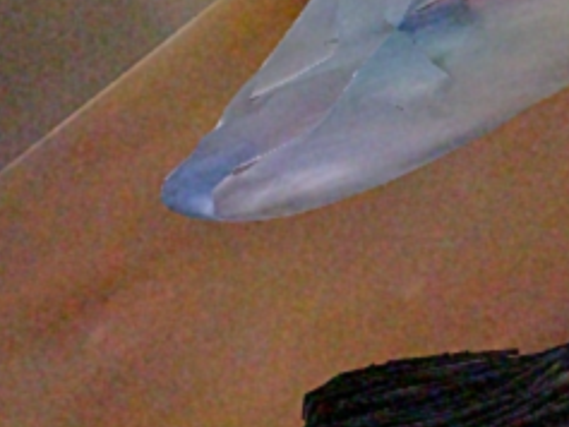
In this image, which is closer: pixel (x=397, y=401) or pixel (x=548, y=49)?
pixel (x=397, y=401)
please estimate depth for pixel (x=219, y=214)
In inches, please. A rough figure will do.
roughly 24 in
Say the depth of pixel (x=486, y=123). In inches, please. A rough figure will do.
roughly 24 in
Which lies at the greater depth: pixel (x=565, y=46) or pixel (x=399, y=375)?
pixel (x=565, y=46)
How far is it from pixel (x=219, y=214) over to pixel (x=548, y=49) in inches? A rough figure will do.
roughly 3 in
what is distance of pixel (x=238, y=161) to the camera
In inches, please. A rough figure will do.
roughly 25 in
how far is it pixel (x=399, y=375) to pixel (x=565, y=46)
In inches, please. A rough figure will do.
roughly 5 in
